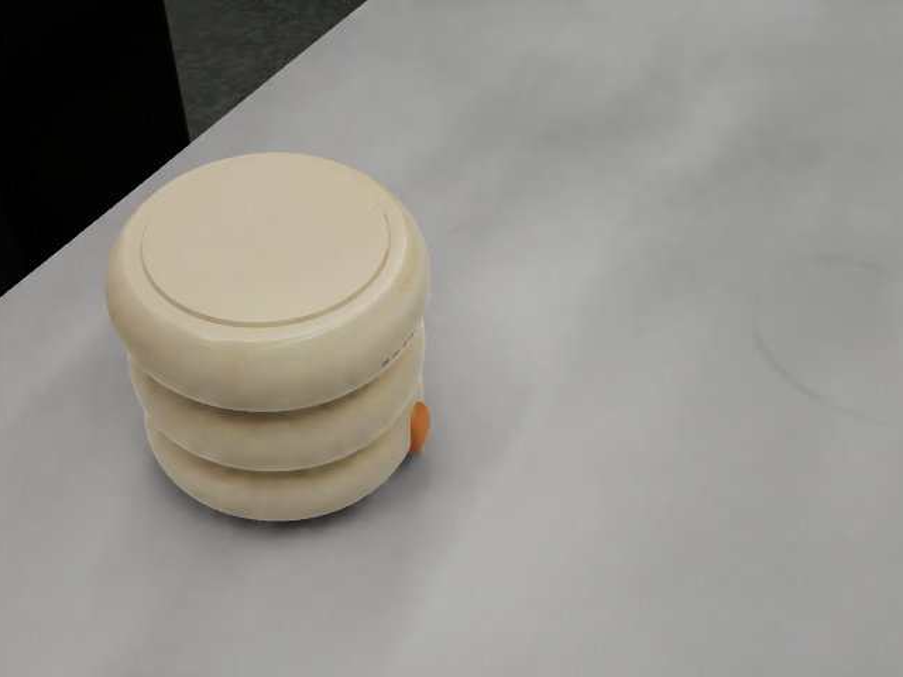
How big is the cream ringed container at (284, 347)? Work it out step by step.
True span: about 12.5 cm
Edges: (266, 152), (270, 520)
Apparent span = sqrt((270 - 266)^2 + (520 - 152)^2) = 368 px
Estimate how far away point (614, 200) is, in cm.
46.8
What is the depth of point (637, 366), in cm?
39.5
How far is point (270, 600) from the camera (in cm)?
31.5
